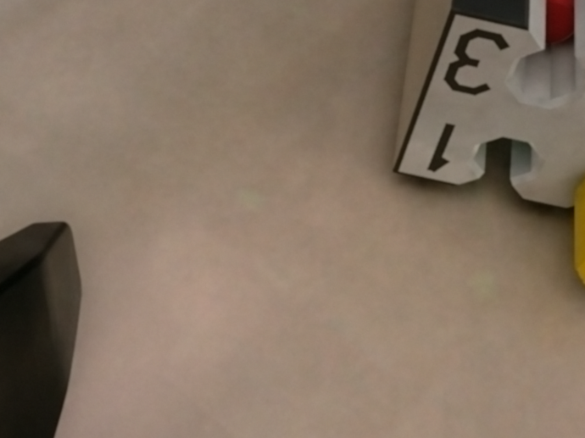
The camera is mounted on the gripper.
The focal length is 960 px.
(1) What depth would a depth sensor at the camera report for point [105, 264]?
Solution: 157 mm
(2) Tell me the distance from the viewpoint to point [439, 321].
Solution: 159 mm
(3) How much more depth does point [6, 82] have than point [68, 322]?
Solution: 69 mm
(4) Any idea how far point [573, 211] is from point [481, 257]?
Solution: 22 mm
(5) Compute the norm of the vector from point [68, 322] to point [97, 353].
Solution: 42 mm
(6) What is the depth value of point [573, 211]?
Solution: 177 mm
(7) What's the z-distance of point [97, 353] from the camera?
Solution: 148 mm
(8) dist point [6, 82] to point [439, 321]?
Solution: 89 mm
